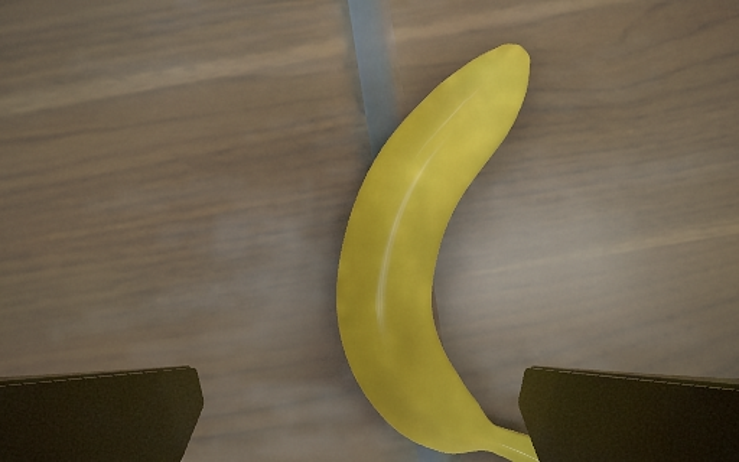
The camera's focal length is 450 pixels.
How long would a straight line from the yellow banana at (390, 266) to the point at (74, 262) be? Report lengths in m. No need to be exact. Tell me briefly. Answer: Going straight from the yellow banana at (390, 266) to the point at (74, 262) covers 0.15 meters.
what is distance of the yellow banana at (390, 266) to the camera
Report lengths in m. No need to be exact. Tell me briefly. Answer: The camera is separated from the yellow banana at (390, 266) by 0.16 meters.
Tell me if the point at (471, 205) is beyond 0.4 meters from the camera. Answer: No
